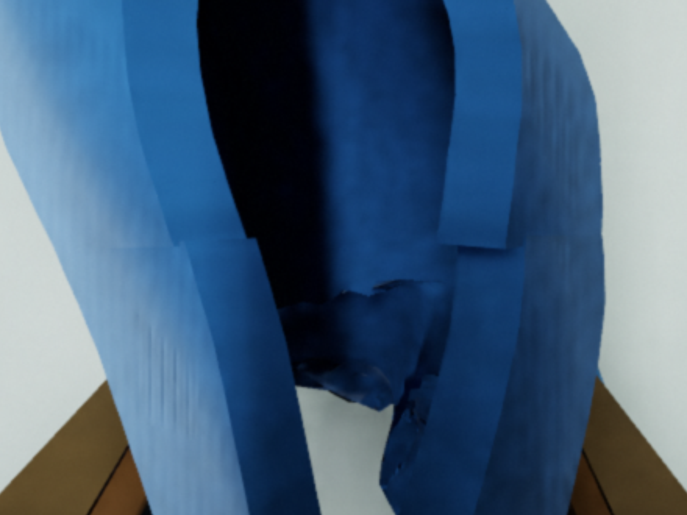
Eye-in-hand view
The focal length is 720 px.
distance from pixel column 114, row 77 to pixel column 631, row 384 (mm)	86
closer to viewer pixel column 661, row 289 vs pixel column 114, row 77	pixel column 114, row 77
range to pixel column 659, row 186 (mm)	95
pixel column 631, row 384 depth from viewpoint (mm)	96
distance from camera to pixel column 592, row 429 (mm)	55
